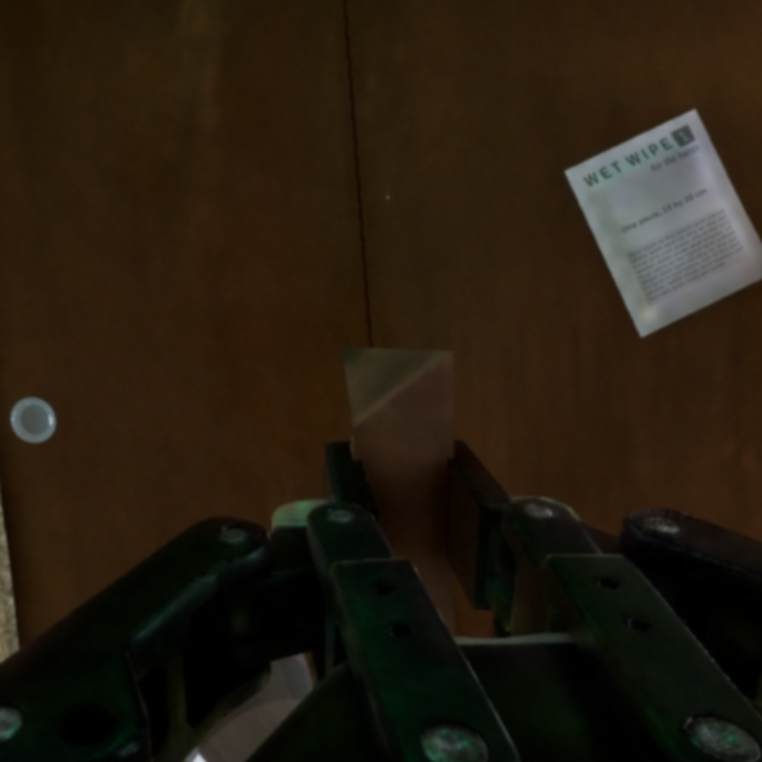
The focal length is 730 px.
- To grasp the small white printed packet, what opening width is needed (metres)?
- 0.064 m
- Let me know the depth of the small white printed packet. I need it in metres.
- 0.313 m
